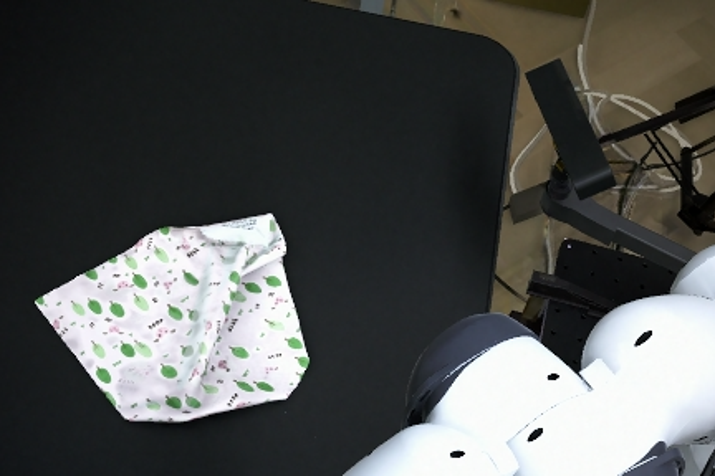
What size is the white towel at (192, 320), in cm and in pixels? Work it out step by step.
Physical span ≈ 24.4 cm
Edge pixels: (69, 348), (291, 298)
Span in pixels = sqrt((291 - 69)^2 + (348 - 298)^2) = 228 px
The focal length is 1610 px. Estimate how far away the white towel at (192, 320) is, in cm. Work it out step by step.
Distance from the camera = focal length * physical span / span in pixels = 1610 * 24.4 / 228 = 172.3 cm
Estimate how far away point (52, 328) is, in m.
1.72
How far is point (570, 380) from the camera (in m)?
1.10
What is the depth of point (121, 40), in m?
1.94
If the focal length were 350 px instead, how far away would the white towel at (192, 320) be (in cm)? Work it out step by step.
Distance from the camera = focal length * physical span / span in pixels = 350 * 24.4 / 228 = 37.5 cm
